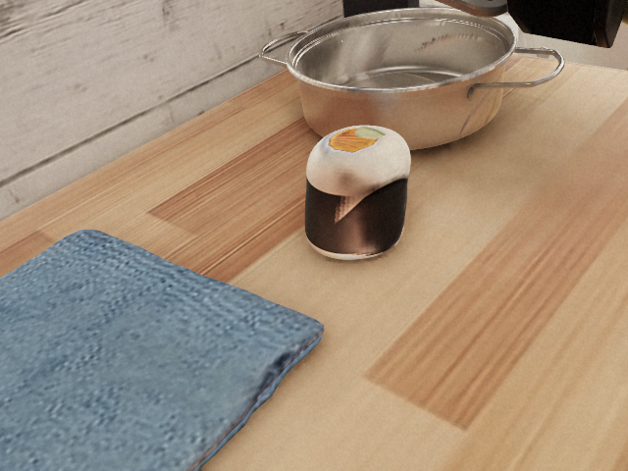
the spot at pixel 3,316 distance from viewpoint = 0.200 meters
the silver metal pot at 429,86 distance from viewpoint = 0.237 meters
the spot at pixel 160,303 distance from viewpoint = 0.194 meters
the spot at pixel 124,258 distance from viewpoint = 0.214 meters
the spot at pixel 149,379 distance from viewpoint = 0.171 meters
the spot at pixel 403,169 distance from viewpoint = 0.192 meters
the silver metal pot at 429,86 / the spot at pixel 3,316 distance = 0.162 meters
depth to the spot at pixel 40,431 = 0.161 meters
